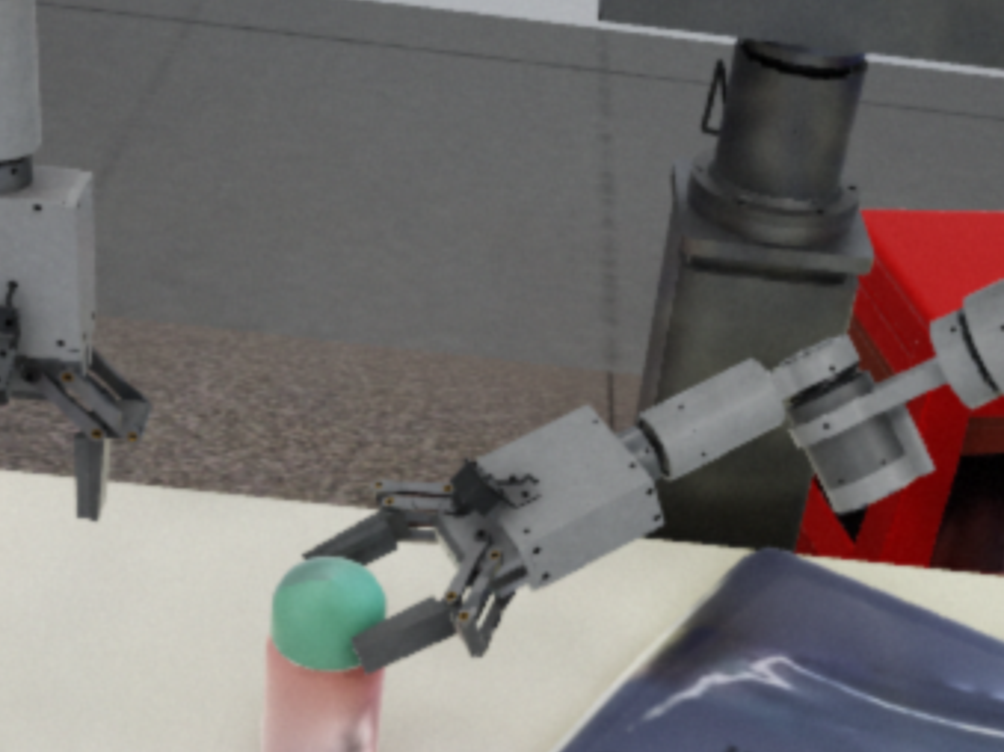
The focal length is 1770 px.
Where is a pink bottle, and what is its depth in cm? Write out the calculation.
Position in the image: (297, 735)
Opposite edges: (260, 717), (381, 728)
Size in the image = sqrt((381 - 260)**2 + (728 - 717)**2) = 121 px
Real size ~ 7.5 cm
Depth = focal length * real size / size in the image = 1770 * 7.5 / 121 = 109.7 cm
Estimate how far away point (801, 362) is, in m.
1.122
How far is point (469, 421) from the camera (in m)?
2.985
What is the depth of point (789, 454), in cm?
143.7
